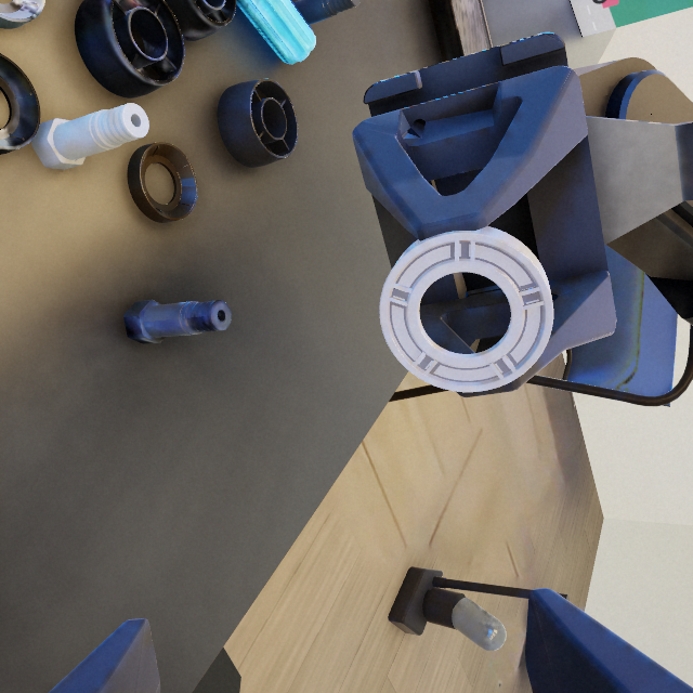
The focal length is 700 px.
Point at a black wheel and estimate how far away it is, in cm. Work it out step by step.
Location: (263, 105)
Edges: (244, 82), (271, 163)
Size in the image = sqrt((271 - 244)^2 + (163 - 82)^2) = 85 px
True size: about 4.5 cm
Depth = focal length * true size / size in the image = 700 * 4.5 / 85 = 37.1 cm
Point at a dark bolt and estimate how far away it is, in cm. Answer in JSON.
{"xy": [144, 330], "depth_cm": 32.6}
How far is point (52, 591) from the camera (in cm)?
29.2
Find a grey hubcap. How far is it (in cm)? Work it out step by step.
Location: (429, 259)
Edges: (381, 325), (552, 297)
Size in the image = sqrt((552 - 381)^2 + (325 - 297)^2) = 173 px
True size: about 3.9 cm
Depth = focal length * true size / size in the image = 700 * 3.9 / 173 = 15.8 cm
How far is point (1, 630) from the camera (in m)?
0.273
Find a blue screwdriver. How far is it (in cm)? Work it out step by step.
Location: (270, 20)
Edges: (262, 36), (297, 8)
Size in the image = sqrt((297 - 262)^2 + (36 - 8)^2) = 45 px
True size: about 2.6 cm
Depth = focal length * true size / size in the image = 700 * 2.6 / 45 = 40.4 cm
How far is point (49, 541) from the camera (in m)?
0.292
